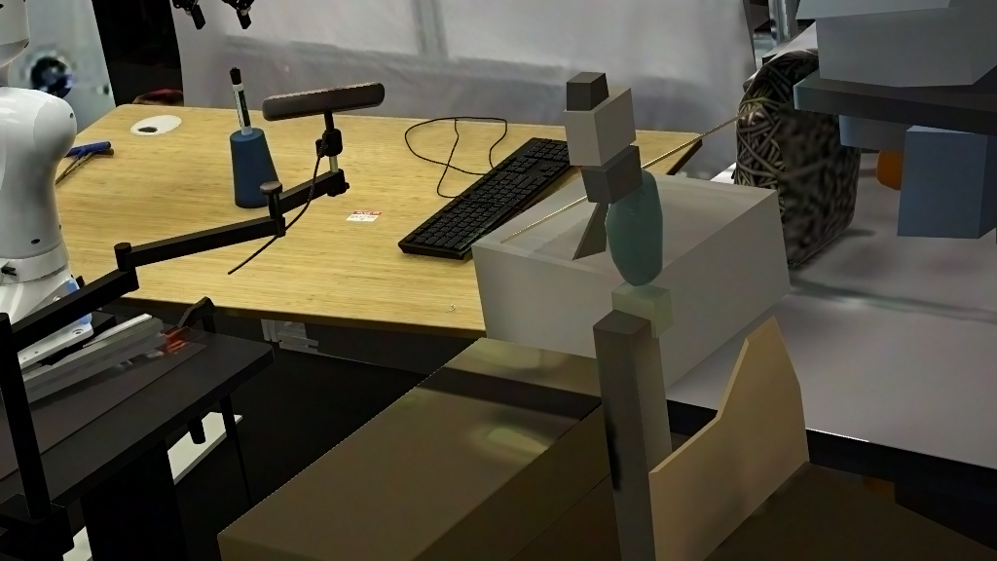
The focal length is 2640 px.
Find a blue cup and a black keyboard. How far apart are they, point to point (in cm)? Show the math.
Blue cup: pixel (251, 149), depth ≈ 452.6 cm
Black keyboard: pixel (511, 183), depth ≈ 443.7 cm
Gap in the image plane ≈ 45.0 cm
Depth gap = 452.6 − 443.7 = 8.9 cm
Straight-line distance = √(gap in the image plane² + depth gap²) = √(45.0² + 8.9²) = 45.9 cm
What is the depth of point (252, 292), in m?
4.247
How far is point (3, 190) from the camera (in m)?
3.871
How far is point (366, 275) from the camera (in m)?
4.245
